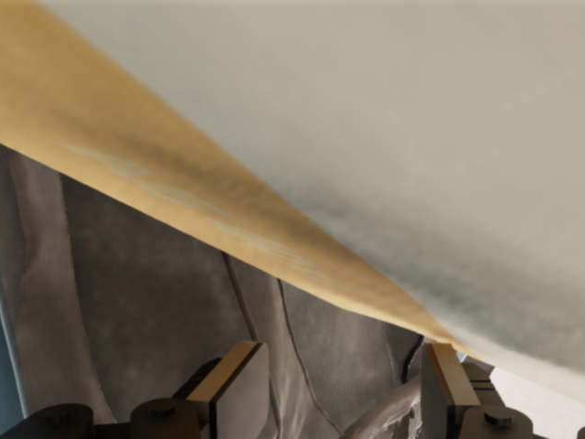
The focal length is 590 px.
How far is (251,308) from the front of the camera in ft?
0.548

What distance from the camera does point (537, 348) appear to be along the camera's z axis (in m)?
0.090

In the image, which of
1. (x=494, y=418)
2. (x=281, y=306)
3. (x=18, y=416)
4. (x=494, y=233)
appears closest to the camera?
(x=494, y=233)

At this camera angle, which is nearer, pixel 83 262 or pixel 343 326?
pixel 83 262

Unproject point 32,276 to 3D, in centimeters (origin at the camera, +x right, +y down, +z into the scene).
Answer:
(-5.2, 1.1, 12.0)

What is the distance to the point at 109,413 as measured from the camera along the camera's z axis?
13.7cm

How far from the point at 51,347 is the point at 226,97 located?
0.106 metres

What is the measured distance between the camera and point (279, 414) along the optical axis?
0.596 feet

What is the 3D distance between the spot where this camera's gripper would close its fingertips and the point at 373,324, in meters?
0.148

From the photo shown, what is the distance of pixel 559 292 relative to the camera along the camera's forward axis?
0.050 m

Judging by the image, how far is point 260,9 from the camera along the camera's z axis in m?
0.025

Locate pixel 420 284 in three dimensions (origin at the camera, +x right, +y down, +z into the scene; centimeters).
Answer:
(1.7, 0.9, 7.8)

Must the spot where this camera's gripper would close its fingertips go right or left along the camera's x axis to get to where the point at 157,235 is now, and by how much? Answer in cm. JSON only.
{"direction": "left", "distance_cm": 4.5}

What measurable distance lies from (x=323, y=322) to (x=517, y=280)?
201 mm

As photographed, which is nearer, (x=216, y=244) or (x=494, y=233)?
(x=494, y=233)

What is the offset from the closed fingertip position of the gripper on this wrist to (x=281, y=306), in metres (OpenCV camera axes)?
(-0.016, -0.015, 0.035)

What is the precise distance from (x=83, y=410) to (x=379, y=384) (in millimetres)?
206

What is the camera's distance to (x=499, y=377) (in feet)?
1.580

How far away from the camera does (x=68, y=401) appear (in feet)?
0.429

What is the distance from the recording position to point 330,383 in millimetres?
261

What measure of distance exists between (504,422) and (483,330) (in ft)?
0.070

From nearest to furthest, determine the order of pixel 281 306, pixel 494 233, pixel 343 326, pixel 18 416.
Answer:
pixel 494 233
pixel 18 416
pixel 281 306
pixel 343 326

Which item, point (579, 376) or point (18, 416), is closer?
point (579, 376)

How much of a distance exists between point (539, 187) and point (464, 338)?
0.336 feet

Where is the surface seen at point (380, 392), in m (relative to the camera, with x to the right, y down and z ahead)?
(0.044, 0.087, 0.296)

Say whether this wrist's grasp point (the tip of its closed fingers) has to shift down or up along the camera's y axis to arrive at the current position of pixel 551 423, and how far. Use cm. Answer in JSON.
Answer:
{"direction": "down", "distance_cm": 11.2}

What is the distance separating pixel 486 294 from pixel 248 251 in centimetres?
6.6
